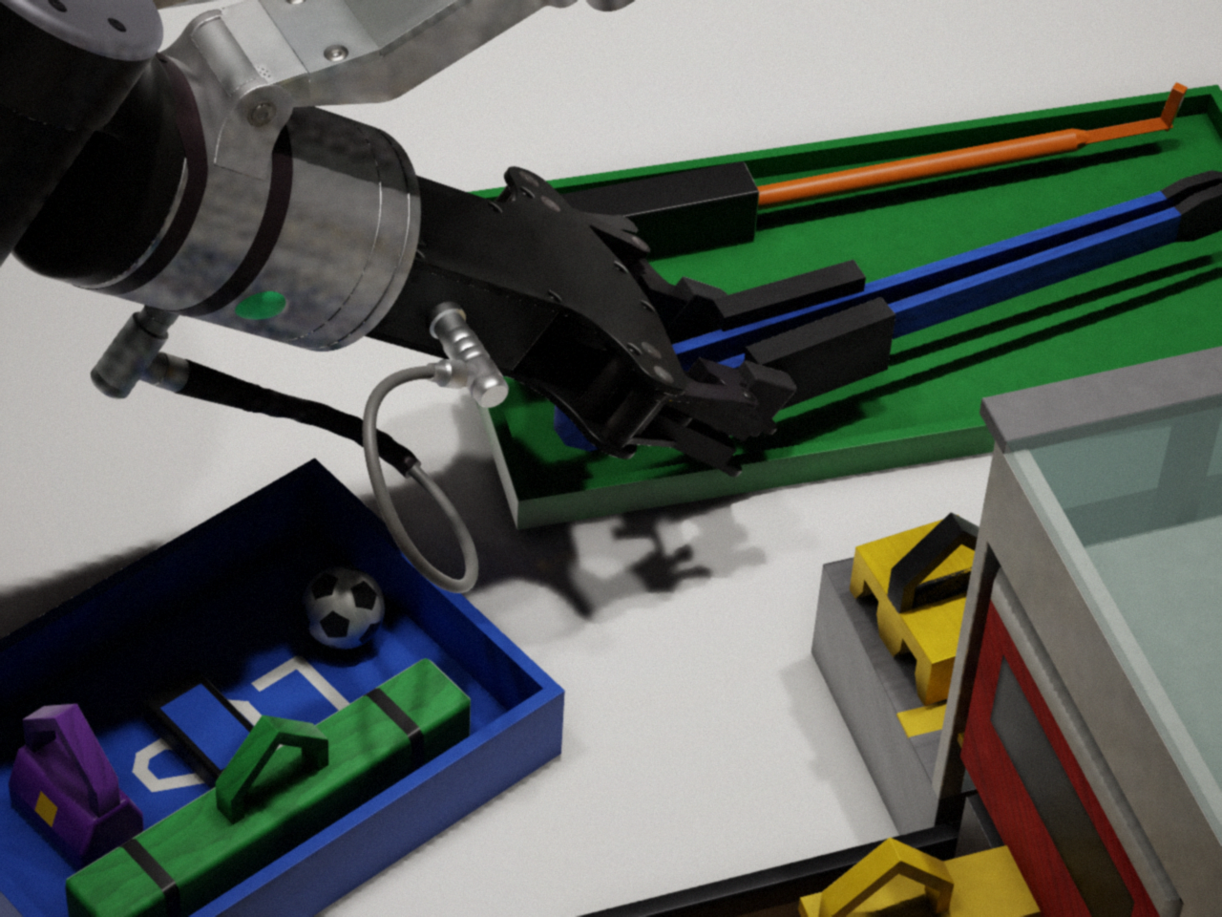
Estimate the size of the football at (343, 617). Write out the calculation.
Physical span ~ 2.2 cm
Endpoints: (343, 565), (343, 648)
Span in pixels = 648 - 565 = 83 px
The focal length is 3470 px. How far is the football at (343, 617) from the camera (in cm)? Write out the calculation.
Distance from the camera = focal length * physical span / span in pixels = 3470 * 2.2 / 83 = 92.0 cm
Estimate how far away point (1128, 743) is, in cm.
72.8
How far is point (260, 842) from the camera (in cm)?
85.6
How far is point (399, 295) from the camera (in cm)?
84.7
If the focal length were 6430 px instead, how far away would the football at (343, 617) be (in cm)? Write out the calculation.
Distance from the camera = focal length * physical span / span in pixels = 6430 * 2.2 / 83 = 170.4 cm
